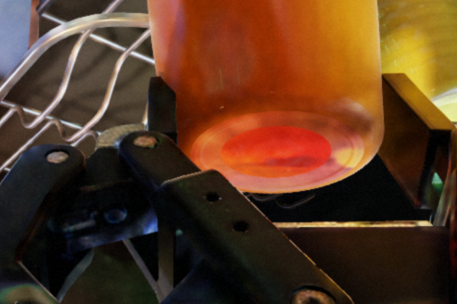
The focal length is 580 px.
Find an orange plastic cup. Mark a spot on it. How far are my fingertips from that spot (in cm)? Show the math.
Where the fingertips would meet: at (269, 100), depth ~ 17.4 cm
Orange plastic cup: at (293, 92), depth ~ 13.6 cm
Forward = object depth - fingertip depth = 13.6 - 17.4 = -3.8 cm
Right of the fingertips ~ -0.3 cm
Down from the fingertips ~ -0.1 cm
Distance = sqrt(forward**2 + right**2 + down**2) = sqrt((-3.8)**2 + (-0.3)**2 + (-0.1)**2) = 3.8 cm
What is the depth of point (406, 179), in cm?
14.5
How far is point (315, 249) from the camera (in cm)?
9.6
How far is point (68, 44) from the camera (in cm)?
37.7
